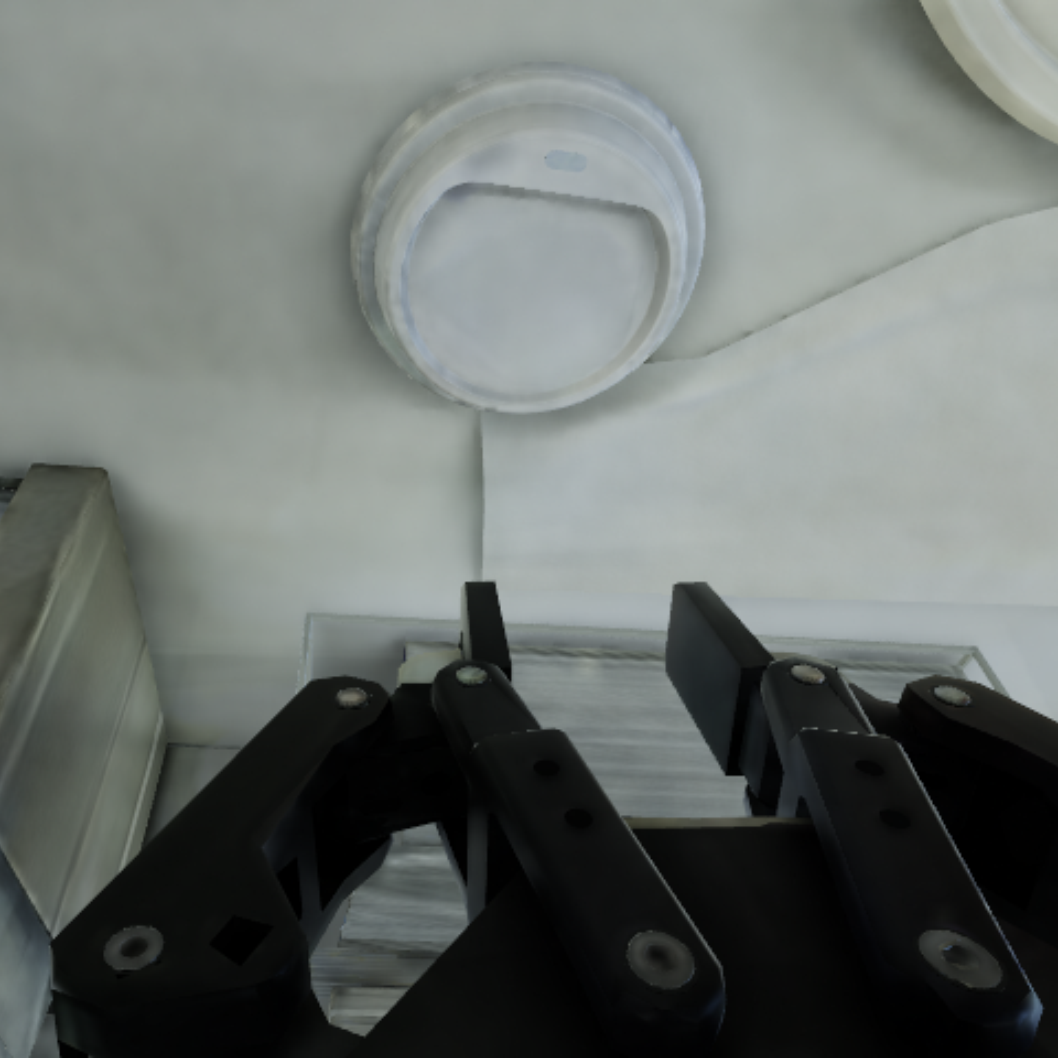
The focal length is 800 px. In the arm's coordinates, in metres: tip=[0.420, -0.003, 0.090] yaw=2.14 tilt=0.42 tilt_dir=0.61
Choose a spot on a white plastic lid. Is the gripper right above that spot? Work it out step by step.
White plastic lid: at (501, 186)
Where the gripper would land: (531, 406)
Error right in the picture ≈ -0.013 m
Error up in the picture ≈ 0.062 m
Picture right, in the arm's axes = (cos(yaw), sin(yaw)) = (cos(2.14), sin(2.14)) = (-0.539, 0.842)
Picture up, in the arm's axes = (-sin(yaw), cos(yaw)) = (-0.842, -0.539)
Move = error right × picture right + error up × picture up = -0.013 × (-0.539, 0.842) + 0.062 × (-0.842, -0.539) = (-0.045, -0.044) m
Target = tip + move = (0.420, -0.003) + (-0.045, -0.044) = (0.375, -0.047) m
Distance to move = √((-0.045)² + (-0.044)²) = 0.063 m
Lined up (within 0.02 m)? 0.063 ≥ 0.02, so no
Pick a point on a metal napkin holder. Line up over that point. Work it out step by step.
Metal napkin holder: at (38, 735)
Where the gripper would land: (531, 406)
Error right in the picture ≈ -0.136 m
Error up in the picture ≈ -0.059 m
Picture right, in the arm's axes = (cos(yaw), sin(yaw)) = (cos(2.14), sin(2.14)) = (-0.539, 0.842)
Picture up, in the arm's axes = (-sin(yaw), cos(yaw)) = (-0.842, -0.539)
Move = error right × picture right + error up × picture up = -0.136 × (-0.539, 0.842) + (-0.059) × (-0.842, -0.539) = (0.123, -0.083) m
Target = tip + move = (0.420, -0.003) + (0.123, -0.083) = (0.543, -0.086) m
Distance to move = √(0.123² + (-0.083)²) = 0.148 m
Lined up already (within 0.02 m)? 0.148 ≥ 0.02, so no
